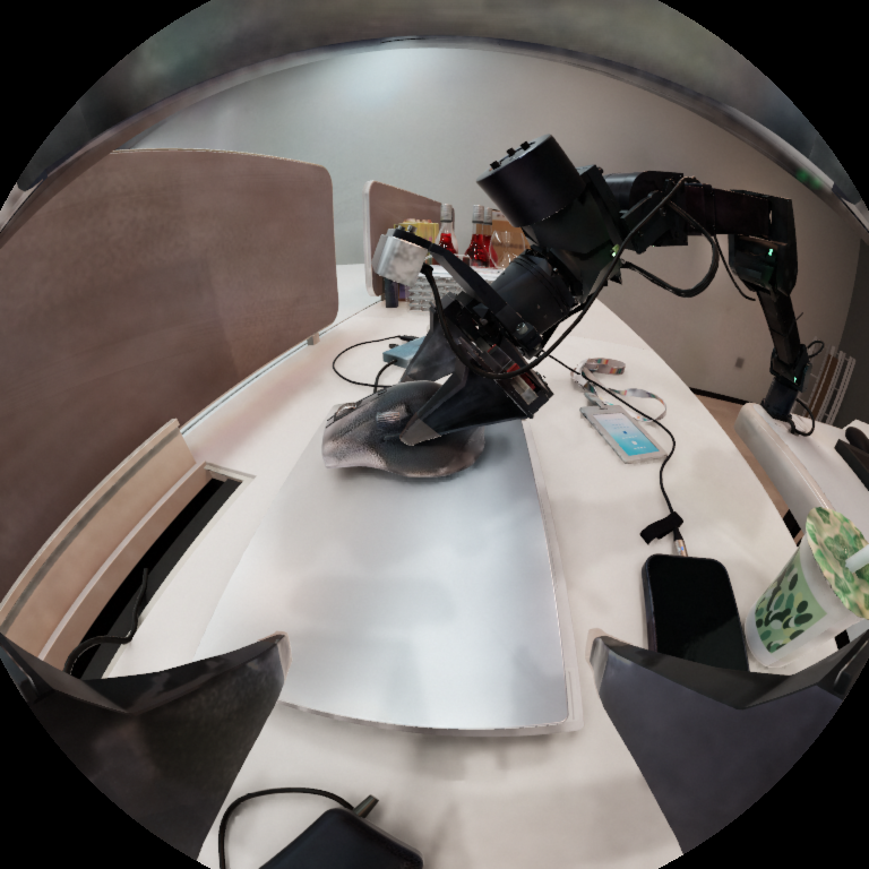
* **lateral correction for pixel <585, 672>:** right
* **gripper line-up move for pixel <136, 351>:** 30.6 centimeters to the left; 15.6 centimeters up
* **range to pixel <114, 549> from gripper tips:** 31.2 centimeters
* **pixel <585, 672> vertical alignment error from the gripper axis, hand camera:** 7.1 centimeters down
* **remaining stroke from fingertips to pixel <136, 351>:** 15.6 centimeters
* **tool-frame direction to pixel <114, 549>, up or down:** down
